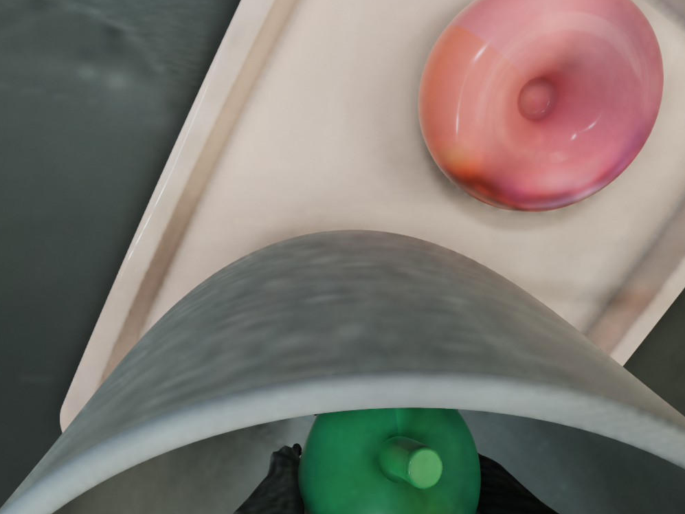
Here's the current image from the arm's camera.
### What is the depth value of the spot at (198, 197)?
15.4 centimeters

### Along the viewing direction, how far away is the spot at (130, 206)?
15.8 centimeters

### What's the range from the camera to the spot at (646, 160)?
16.1 centimeters

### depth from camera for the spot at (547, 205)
13.8 centimeters

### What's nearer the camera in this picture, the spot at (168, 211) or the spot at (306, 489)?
The spot at (306, 489)

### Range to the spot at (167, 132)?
15.1 centimeters

